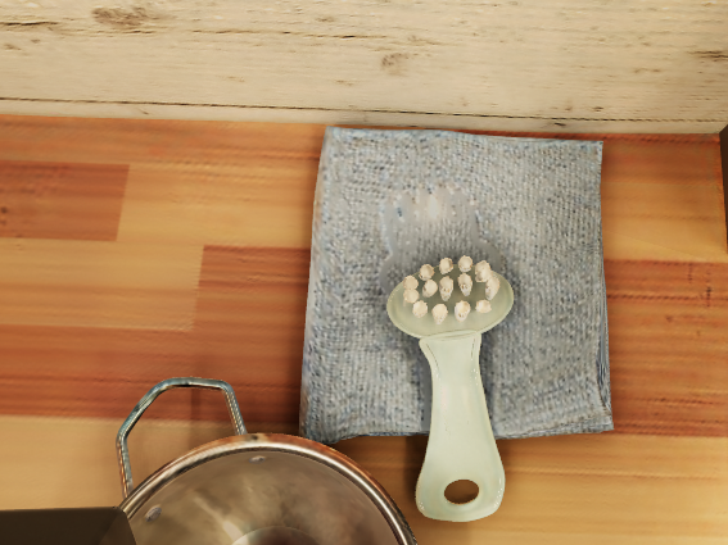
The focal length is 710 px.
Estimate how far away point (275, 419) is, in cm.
23.5
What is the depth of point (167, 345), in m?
0.241
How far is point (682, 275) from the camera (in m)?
0.253
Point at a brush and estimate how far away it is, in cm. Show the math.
Location: (464, 448)
Edge pixels: (439, 519), (451, 263)
Size in the image = √((451 − 439)² + (519 − 263)²) = 256 px
Actual size ≈ 8.0 cm
Depth = focal length × actual size / size in the image = 710 × 8.0 / 256 = 22.2 cm
